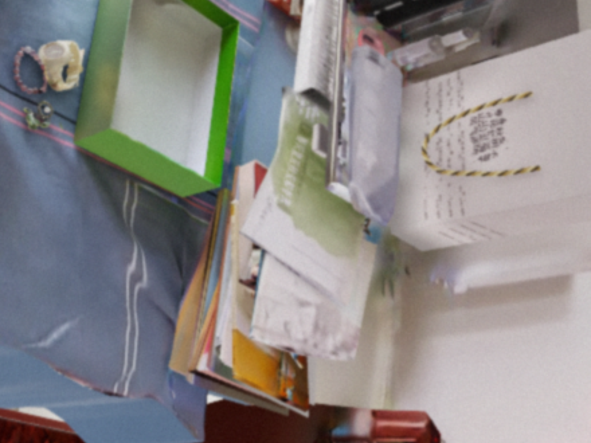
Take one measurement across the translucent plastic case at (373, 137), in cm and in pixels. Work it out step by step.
Physical span ≈ 23.7 cm
Opposite edges: (371, 220), (377, 51)
Span in the image = √((377 − 371)² + (220 − 51)²) = 169 px
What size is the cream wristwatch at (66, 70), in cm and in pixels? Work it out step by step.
Physical span ≈ 6.3 cm
Opposite edges: (57, 41), (73, 88)
Span in the image = √((73 − 57)² + (88 − 41)²) = 50 px
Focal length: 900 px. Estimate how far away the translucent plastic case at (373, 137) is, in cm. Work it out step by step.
Depth = focal length × physical span ÷ span in the image = 900 × 23.7 ÷ 169 = 126.2 cm
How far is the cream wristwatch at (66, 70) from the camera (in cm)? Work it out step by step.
Depth = focal length × physical span ÷ span in the image = 900 × 6.3 ÷ 50 = 113.4 cm
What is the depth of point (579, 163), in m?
1.08
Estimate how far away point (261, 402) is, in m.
1.26
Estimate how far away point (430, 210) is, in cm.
120.0
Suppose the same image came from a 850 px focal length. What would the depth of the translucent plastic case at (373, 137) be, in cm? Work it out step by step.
Depth = focal length × physical span ÷ span in the image = 850 × 23.7 ÷ 169 = 119.2 cm
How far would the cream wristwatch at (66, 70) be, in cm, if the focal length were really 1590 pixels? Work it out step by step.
Depth = focal length × physical span ÷ span in the image = 1590 × 6.3 ÷ 50 = 200.3 cm
